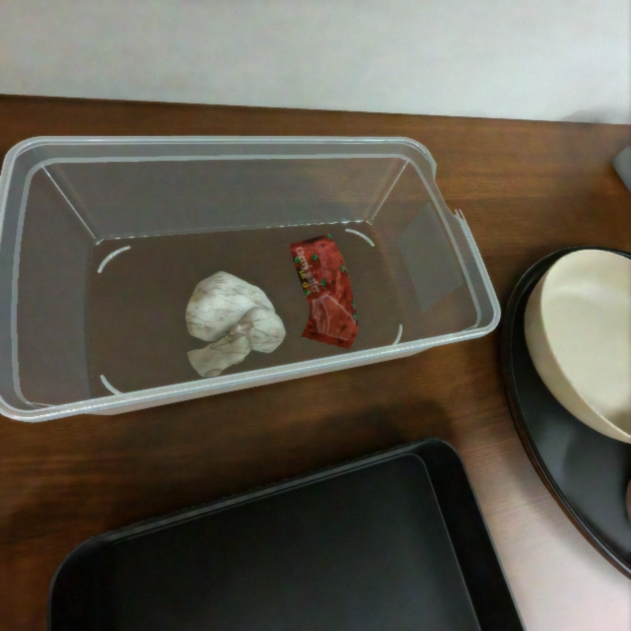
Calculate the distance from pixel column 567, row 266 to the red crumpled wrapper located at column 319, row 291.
0.282 m
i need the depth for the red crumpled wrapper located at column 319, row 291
0.318 m
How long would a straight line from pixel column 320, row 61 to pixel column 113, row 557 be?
0.495 m
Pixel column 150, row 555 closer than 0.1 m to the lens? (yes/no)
no
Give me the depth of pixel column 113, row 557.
0.230 m
